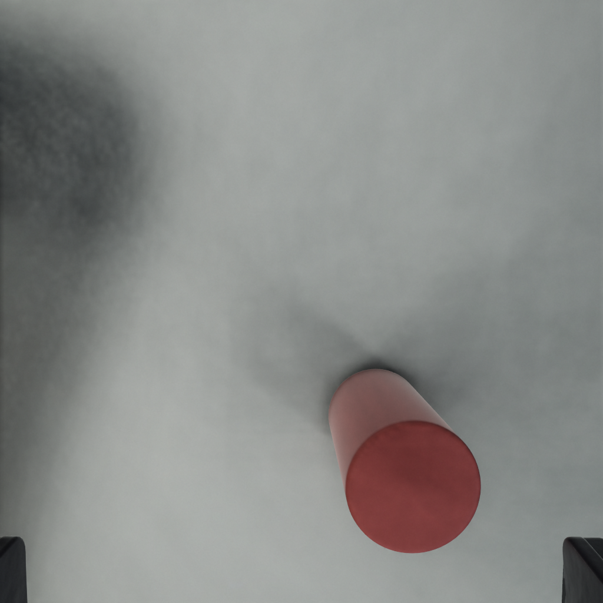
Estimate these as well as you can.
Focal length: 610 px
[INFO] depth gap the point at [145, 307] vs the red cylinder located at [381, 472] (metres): 0.06
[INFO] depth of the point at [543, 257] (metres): 0.19
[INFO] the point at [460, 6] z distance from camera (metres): 0.18
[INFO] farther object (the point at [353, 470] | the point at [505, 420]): point at [505, 420]
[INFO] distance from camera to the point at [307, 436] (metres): 0.19
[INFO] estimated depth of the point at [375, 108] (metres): 0.18
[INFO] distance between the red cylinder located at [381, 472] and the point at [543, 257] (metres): 0.10
